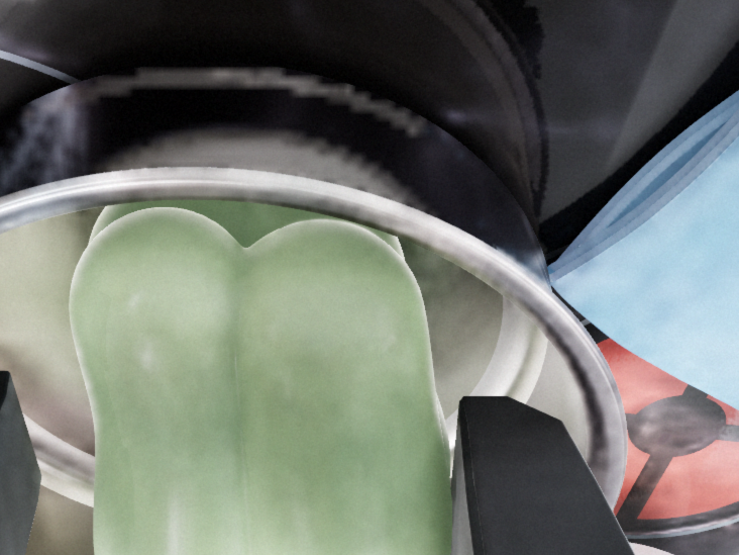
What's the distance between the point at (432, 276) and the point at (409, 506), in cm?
3.8 centimeters
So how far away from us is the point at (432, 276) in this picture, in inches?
5.9 inches
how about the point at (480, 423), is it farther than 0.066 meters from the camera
yep
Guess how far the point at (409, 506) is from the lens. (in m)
0.122 meters
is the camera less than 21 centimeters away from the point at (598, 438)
yep
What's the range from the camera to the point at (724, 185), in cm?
13.5 centimeters
